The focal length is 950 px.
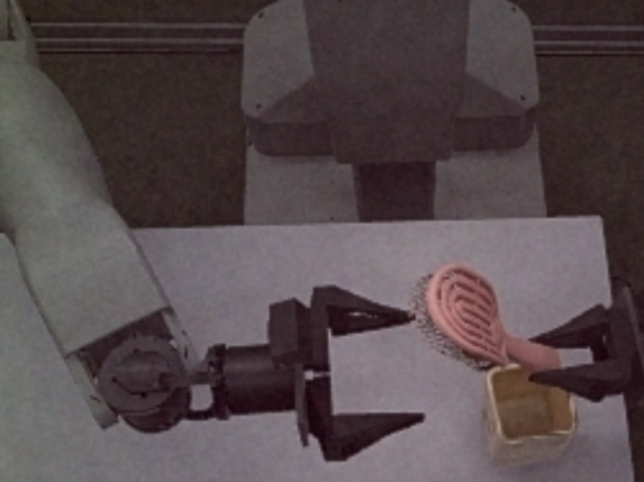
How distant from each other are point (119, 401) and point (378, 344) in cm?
38.4

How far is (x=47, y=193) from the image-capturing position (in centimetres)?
82.2

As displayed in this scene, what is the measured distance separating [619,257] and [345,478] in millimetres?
969

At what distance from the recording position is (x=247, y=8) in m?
2.117

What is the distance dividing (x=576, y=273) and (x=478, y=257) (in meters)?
0.116

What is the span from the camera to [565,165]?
6.151 ft

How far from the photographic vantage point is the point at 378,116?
4.064 feet

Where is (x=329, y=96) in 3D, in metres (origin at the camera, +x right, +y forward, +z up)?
(0.011, 1.201, 0.180)

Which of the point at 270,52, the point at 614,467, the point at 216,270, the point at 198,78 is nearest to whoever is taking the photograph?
the point at 614,467

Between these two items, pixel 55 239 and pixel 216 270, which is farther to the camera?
pixel 216 270

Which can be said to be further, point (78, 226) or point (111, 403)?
point (78, 226)

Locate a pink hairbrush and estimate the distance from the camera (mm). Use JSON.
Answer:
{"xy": [463, 324], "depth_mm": 709}

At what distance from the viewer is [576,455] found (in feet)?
3.245

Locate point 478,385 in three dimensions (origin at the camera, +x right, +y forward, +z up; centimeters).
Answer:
(17.3, 103.5, -16.1)

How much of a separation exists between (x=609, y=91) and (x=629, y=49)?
10.5cm

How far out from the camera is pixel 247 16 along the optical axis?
2.107 m

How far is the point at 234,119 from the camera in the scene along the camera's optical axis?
1989mm

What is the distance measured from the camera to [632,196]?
1.830m
